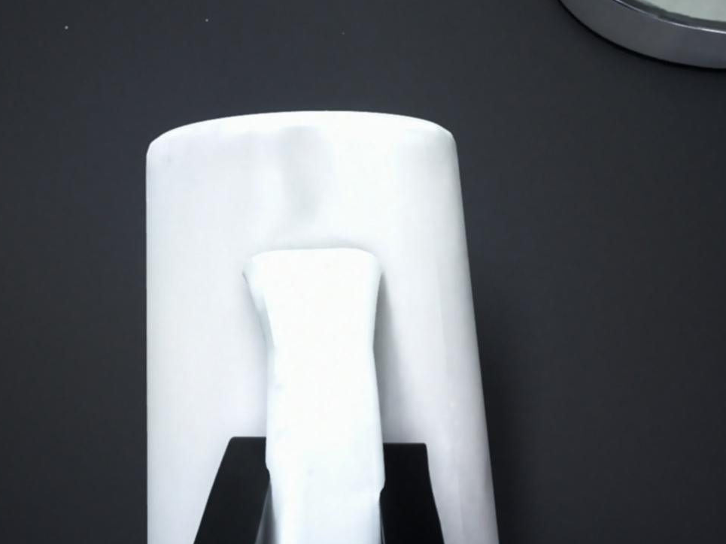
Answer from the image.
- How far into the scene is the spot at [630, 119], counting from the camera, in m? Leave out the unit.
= 0.272
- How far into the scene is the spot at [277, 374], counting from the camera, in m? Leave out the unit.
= 0.092
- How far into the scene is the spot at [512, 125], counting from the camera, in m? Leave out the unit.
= 0.270
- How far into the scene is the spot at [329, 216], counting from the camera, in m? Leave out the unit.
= 0.111
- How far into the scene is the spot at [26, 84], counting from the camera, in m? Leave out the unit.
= 0.279
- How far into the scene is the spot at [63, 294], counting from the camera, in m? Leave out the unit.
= 0.234
